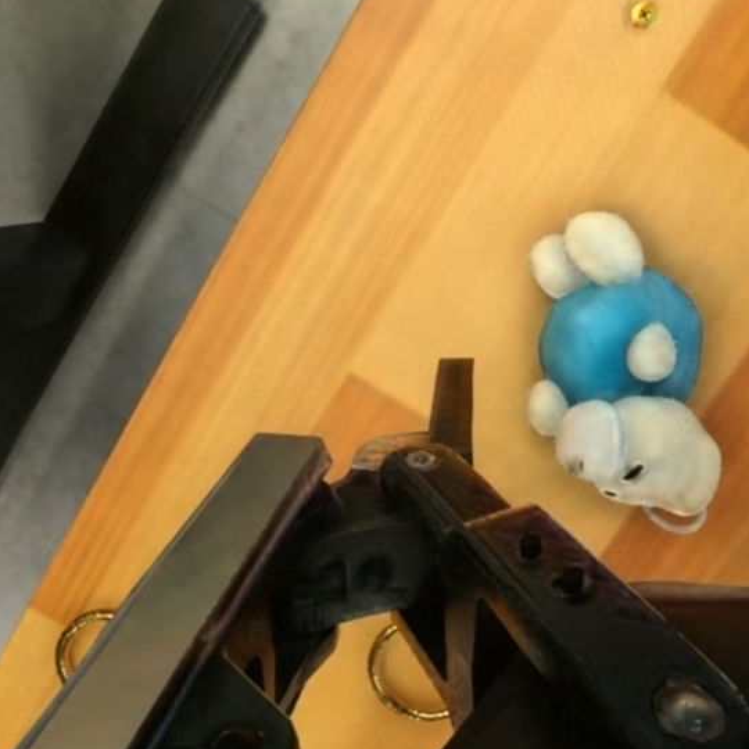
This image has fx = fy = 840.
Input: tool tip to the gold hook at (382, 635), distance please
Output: Approx. 5.0 inches.
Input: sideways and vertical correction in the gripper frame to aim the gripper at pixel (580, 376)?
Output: Left by 0.3 inches / down by 0.5 inches.
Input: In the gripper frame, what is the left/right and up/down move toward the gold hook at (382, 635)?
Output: Left by 2.4 inches / down by 4.0 inches.
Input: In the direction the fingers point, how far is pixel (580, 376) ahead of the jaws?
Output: Approx. 1.4 inches.
